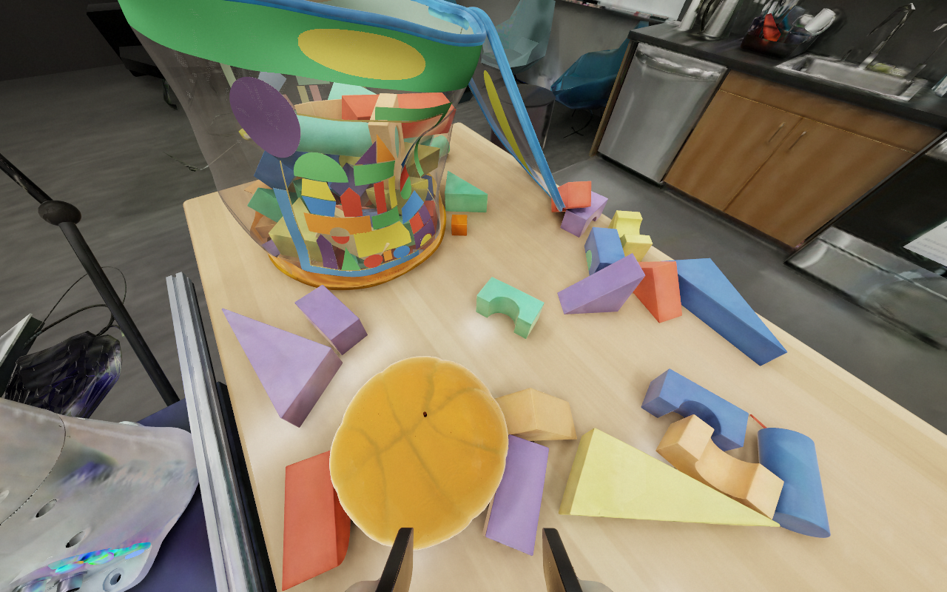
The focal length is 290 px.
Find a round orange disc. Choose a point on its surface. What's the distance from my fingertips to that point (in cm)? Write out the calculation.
Where the fingertips would meet: at (477, 539), depth ≈ 14.3 cm
Round orange disc: at (434, 445), depth ≈ 19.3 cm
Ahead = object depth - fingertip depth = 19.3 - 14.3 = 5.0 cm
Right of the fingertips ≈ -2.8 cm
Down from the fingertips ≈ -2.1 cm
Distance = sqrt(ahead^2 + right^2 + down^2) = sqrt(5.0^2 + (-2.8)^2 + (-2.1)^2) = 6.1 cm
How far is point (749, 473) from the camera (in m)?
0.253
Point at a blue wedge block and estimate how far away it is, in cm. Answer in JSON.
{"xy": [709, 308], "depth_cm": 37.1}
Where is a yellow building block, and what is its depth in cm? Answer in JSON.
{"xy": [659, 493], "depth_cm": 23.8}
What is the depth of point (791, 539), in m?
0.252
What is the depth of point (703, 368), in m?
0.346
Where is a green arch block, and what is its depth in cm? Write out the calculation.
Location: (521, 309)
Opposite edges: (480, 291), (536, 321)
Size in the image = sqrt((536 - 480)^2 + (321 - 291)^2) = 64 px
True size ≈ 7.9 cm
Distance = focal length * true size / size in the image = 290 * 7.9 / 64 = 35.8 cm
